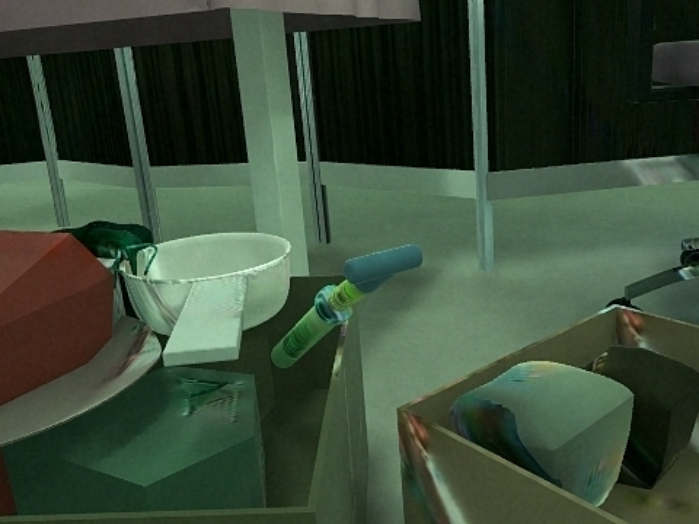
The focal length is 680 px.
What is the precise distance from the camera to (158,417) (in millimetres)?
595

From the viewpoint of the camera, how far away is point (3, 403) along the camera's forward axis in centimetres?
60.1

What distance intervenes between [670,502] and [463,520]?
0.726 feet

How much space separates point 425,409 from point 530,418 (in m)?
0.084

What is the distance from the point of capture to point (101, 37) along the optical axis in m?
1.624

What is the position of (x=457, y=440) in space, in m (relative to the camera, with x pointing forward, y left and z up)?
(0.482, -0.077, -0.126)

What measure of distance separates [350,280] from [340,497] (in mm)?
159

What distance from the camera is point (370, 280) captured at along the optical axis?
479 millimetres

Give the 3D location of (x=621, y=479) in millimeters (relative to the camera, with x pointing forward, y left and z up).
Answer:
(621, -250, -200)

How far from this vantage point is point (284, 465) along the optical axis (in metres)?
0.667

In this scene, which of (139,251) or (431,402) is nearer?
(431,402)

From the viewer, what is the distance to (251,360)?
2.384 ft

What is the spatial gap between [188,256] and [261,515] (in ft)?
1.584

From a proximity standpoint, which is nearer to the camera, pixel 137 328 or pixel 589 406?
pixel 589 406

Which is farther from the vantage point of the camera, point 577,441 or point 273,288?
point 273,288

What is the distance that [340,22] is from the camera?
1.386 metres

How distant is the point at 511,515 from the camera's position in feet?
1.493
